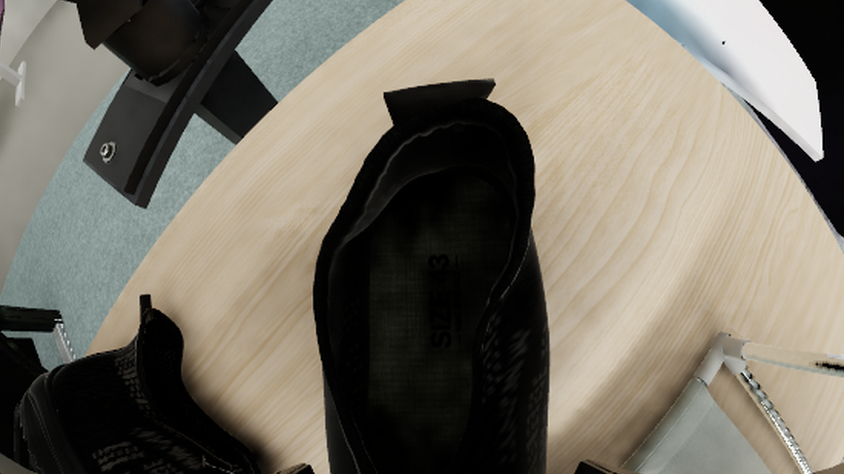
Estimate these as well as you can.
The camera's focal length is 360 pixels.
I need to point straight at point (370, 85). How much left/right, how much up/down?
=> 4.3 centimetres to the left, 11.9 centimetres up
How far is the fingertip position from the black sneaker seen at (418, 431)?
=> ~6.0 centimetres
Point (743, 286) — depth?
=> ~17.5 centimetres
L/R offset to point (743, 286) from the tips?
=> 20.0 centimetres to the right
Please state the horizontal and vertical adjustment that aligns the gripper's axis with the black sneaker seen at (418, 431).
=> 1.2 centimetres to the left, 3.6 centimetres down
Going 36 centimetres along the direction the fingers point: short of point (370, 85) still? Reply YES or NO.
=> NO
